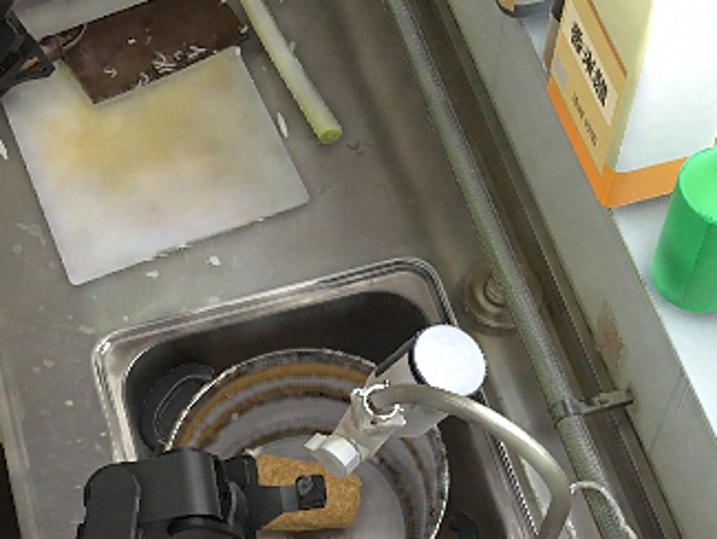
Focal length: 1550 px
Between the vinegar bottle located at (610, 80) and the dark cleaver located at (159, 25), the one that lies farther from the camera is the dark cleaver.
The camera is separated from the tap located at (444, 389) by 1.20 meters.
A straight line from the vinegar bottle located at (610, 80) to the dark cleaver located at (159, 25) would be 0.69 meters long.
